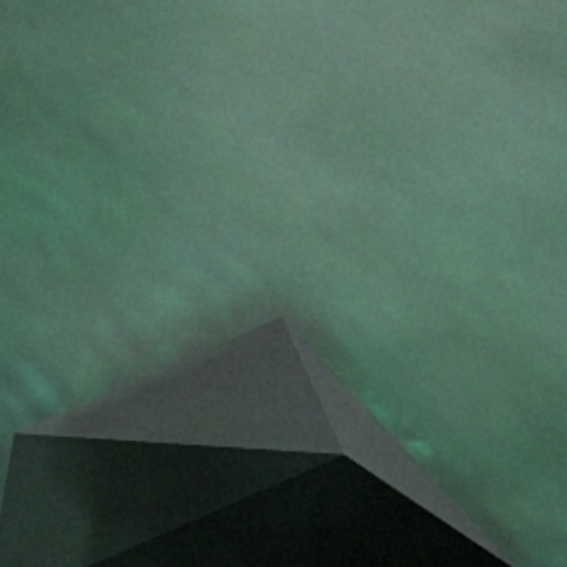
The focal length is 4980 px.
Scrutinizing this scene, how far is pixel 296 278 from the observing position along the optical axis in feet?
1.996

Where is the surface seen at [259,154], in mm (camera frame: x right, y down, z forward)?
(-3, -16, 629)

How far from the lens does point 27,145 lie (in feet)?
2.059

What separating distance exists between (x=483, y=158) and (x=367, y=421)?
0.065 metres

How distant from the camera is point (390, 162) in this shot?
2.066 ft

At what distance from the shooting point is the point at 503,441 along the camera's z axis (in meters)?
0.584

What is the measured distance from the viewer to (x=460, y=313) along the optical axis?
605 millimetres

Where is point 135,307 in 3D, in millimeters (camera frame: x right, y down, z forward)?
(-18, 3, 601)

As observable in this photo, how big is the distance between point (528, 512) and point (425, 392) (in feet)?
0.081

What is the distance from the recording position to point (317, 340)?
59.8 cm

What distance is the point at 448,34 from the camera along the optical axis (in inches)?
25.78

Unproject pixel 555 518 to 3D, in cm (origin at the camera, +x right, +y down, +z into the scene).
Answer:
(3.1, 2.7, 57.3)

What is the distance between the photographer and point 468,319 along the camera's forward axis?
1.980 ft

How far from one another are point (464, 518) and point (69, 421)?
0.047 metres

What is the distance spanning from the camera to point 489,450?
0.583 m
